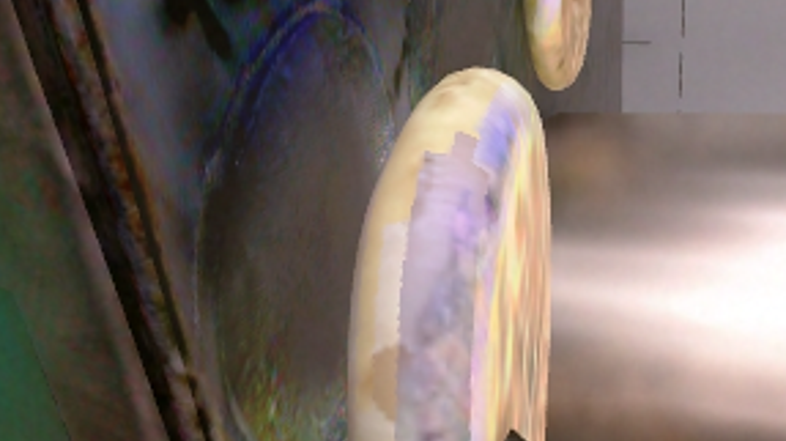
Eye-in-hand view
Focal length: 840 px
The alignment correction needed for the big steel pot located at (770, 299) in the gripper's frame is 0.168 metres right and 0.064 metres down.
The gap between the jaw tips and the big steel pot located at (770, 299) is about 0.318 metres.
